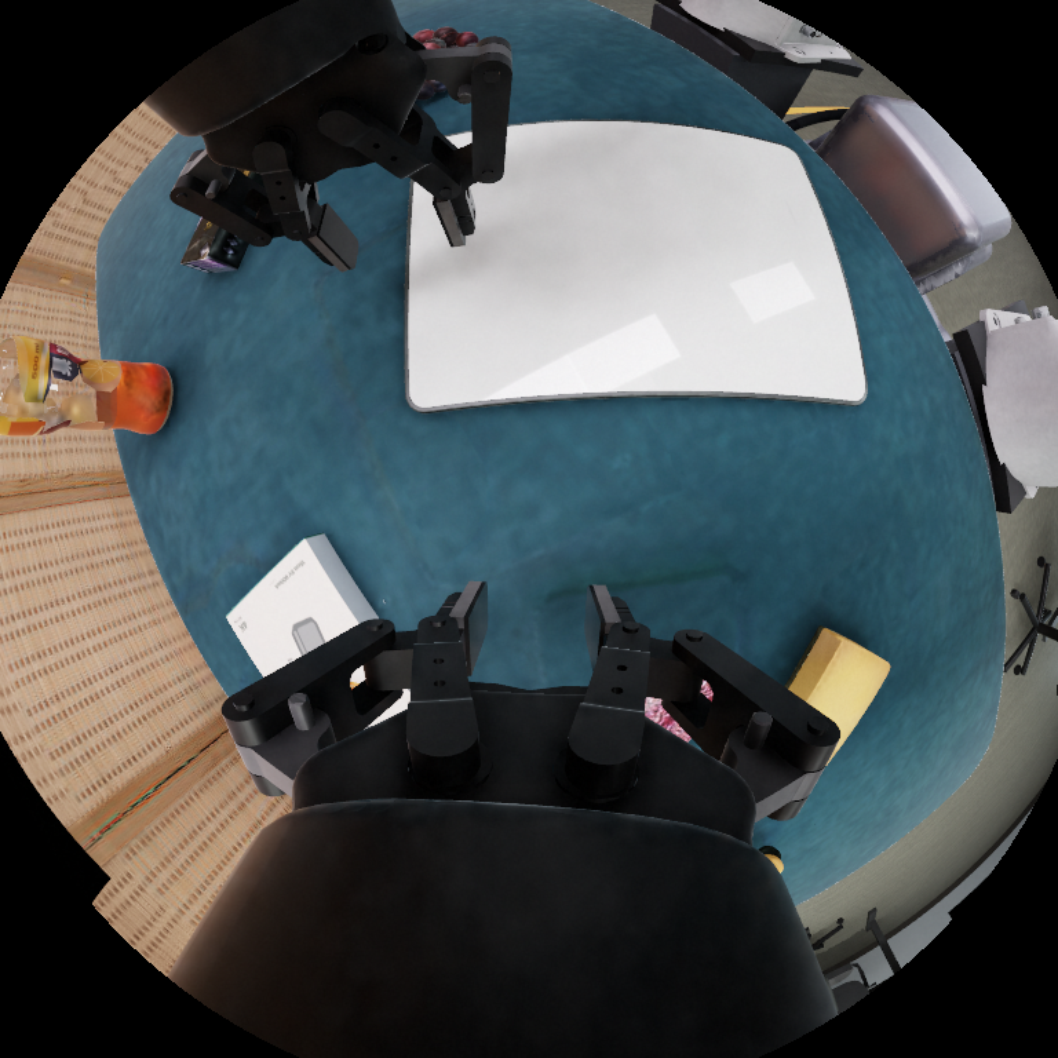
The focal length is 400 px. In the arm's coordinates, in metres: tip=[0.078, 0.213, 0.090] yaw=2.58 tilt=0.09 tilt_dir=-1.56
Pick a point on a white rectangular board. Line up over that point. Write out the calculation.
White rectangular board: pixel (708, 261)
Where the gripper would land: (546, 567)
Offset right in the image ≈ 0.097 m
Offset up in the image ≈ 0.192 m
Image right, in the arm's axes = (cos(yaw), sin(yaw)) = (cos(2.58), sin(2.58)) = (-0.846, 0.533)
Image up, in the arm's axes = (-sin(yaw), cos(yaw)) = (-0.533, -0.846)
Move = offset right × image right + offset up × image up = 0.097 × (-0.846, 0.533) + 0.192 × (-0.533, -0.846) = (-0.184, -0.111) m
Target = tip + move = (0.078, 0.213) + (-0.184, -0.111) = (-0.106, 0.102) m
Length of the move = √((-0.184)² + (-0.111)²) = 0.215 m
Lined up to begin with (within 0.02 m)? 0.215 ≥ 0.02, so no
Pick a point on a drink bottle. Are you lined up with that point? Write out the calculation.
Drink bottle: pixel (109, 387)
Where the gripper would land: (546, 567)
Offset right in the image ≈ -0.331 m
Offset up in the image ≈ 0.131 m
Image right, in the arm's axes = (cos(yaw), sin(yaw)) = (cos(2.58), sin(2.58)) = (-0.846, 0.533)
Image up, in the arm's axes = (-sin(yaw), cos(yaw)) = (-0.533, -0.846)
Move = offset right × image right + offset up × image up = -0.331 × (-0.846, 0.533) + 0.131 × (-0.533, -0.846) = (0.210, -0.287) m
Target = tip + move = (0.078, 0.213) + (0.210, -0.287) = (0.288, -0.074) m
Length of the move = √(0.210² + (-0.287)²) = 0.356 m
Lined up (within 0.02 m)? 0.356 ≥ 0.02, so no
